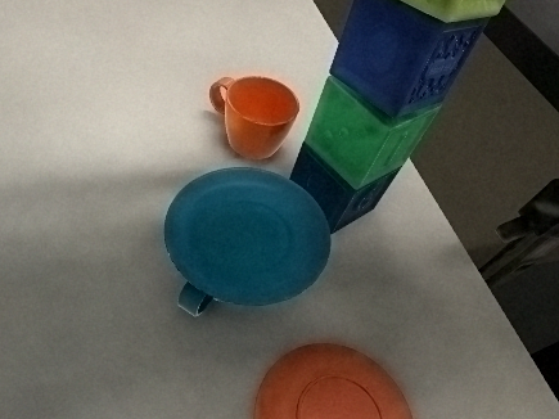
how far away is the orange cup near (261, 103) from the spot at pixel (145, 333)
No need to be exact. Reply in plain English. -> A string stretched from the spot at pixel (145, 333) to the orange cup near (261, 103) would measure 9 inches.
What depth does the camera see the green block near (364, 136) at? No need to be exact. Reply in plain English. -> As far as I can tell, the green block near (364, 136) is 11 inches from the camera.
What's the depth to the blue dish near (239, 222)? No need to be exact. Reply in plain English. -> The distance between the lens and the blue dish near (239, 222) is 10 inches.
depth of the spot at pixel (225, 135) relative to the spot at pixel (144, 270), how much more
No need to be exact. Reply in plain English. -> The distance from the camera to the spot at pixel (225, 135) exceeds that to the spot at pixel (144, 270) by 4 inches.
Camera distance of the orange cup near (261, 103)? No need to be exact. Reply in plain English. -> The distance from the camera to the orange cup near (261, 103) is 15 inches.
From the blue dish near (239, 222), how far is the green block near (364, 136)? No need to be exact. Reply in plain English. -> The real-world distance between the blue dish near (239, 222) and the green block near (364, 136) is approximately 4 inches.
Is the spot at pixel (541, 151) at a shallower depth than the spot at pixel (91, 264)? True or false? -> false
